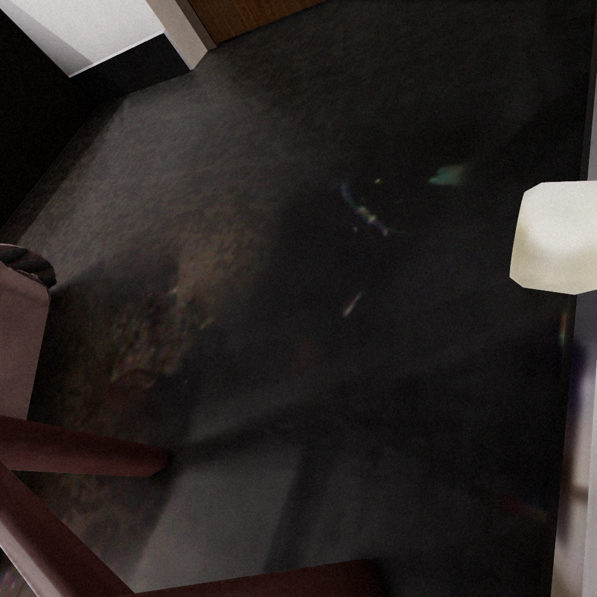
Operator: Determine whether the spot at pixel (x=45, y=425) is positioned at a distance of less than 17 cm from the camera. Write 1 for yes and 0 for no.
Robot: 0
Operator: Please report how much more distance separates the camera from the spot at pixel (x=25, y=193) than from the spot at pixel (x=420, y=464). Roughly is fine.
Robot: roughly 85 cm
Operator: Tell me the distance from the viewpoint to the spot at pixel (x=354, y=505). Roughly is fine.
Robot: roughly 30 cm
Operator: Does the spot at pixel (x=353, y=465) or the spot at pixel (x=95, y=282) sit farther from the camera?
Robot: the spot at pixel (x=95, y=282)
